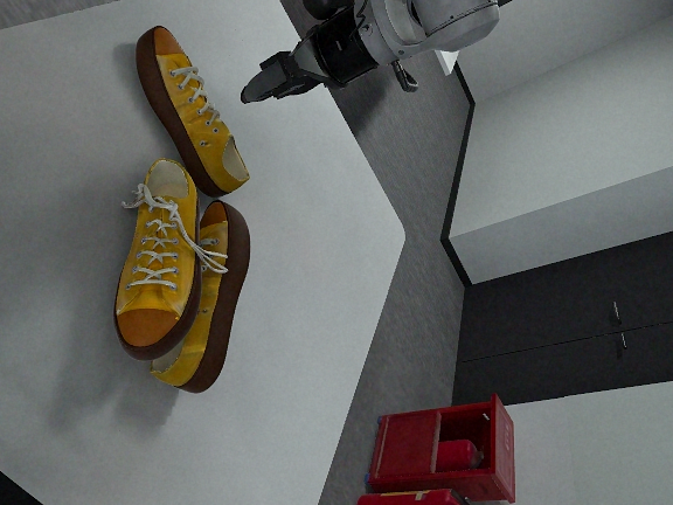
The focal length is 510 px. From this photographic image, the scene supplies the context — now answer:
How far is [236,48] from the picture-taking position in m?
0.903

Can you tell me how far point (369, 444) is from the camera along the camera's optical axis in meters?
2.289

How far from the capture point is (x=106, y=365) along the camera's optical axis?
20.56 inches

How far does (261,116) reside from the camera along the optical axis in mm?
905

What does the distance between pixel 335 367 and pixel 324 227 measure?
10.52 inches

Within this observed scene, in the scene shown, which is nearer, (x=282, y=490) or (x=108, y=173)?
(x=108, y=173)

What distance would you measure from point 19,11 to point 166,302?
4.511 ft

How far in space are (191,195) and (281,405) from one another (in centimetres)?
32.8

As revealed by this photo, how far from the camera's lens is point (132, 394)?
1.762ft

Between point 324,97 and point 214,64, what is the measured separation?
362 mm

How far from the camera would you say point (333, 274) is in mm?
957

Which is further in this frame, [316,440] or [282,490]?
[316,440]

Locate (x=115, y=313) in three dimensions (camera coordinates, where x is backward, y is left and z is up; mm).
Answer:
(-508, 221, -61)

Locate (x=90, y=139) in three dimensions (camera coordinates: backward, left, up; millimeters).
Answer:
(-586, 283, 130)

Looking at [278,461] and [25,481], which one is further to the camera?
[278,461]

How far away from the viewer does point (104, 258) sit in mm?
556

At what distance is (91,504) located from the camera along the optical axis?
18.49 inches
